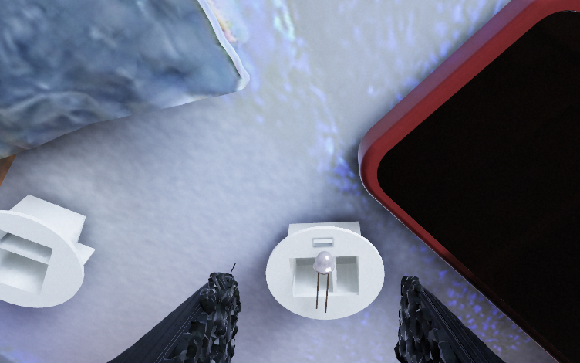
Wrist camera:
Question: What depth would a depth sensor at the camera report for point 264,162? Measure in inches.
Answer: 4.6 inches.

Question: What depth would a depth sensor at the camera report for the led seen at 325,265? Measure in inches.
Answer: 4.2 inches.

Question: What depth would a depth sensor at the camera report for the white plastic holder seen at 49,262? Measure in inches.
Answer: 4.7 inches.

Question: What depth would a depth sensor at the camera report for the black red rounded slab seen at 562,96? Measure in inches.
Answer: 3.4 inches.

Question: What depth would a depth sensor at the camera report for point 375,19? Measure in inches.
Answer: 3.8 inches.

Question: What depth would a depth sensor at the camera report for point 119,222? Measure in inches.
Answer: 5.2 inches.

